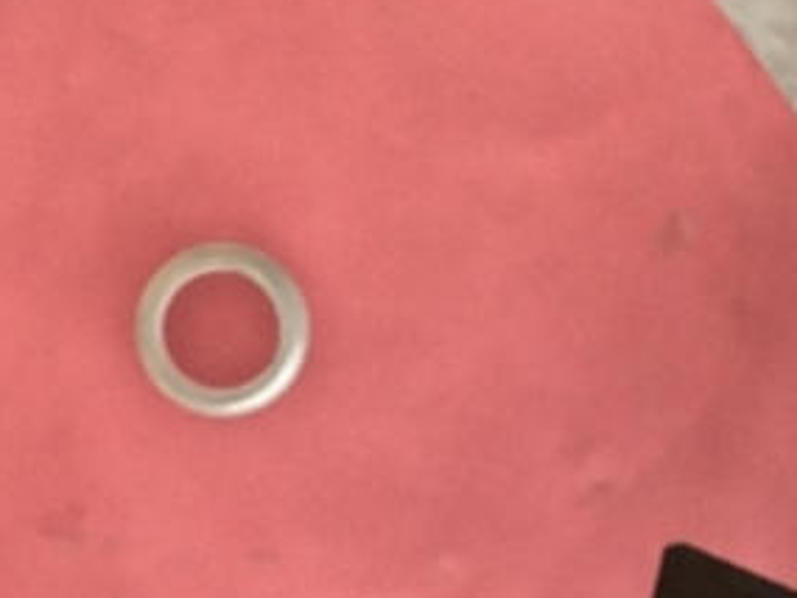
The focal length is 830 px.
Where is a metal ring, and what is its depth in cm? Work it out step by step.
Location: (158, 353)
Endpoints: (223, 243), (223, 416)
Apparent size = 416 - 243 = 173 px
Actual size ~ 3.7 cm
Distance from the camera = focal length * actual size / apparent size = 830 * 3.7 / 173 = 17.8 cm
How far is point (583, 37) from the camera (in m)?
0.20
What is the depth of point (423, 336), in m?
0.18
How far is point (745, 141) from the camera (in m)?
0.19
